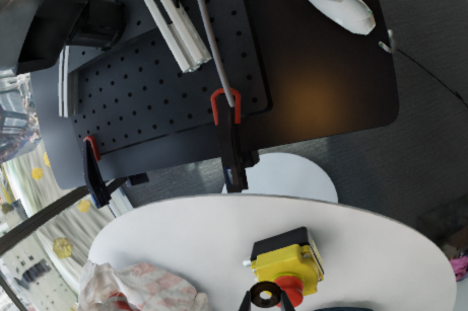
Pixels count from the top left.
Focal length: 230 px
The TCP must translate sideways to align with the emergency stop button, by 20 millimetres right.
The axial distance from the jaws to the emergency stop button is 92 millimetres.
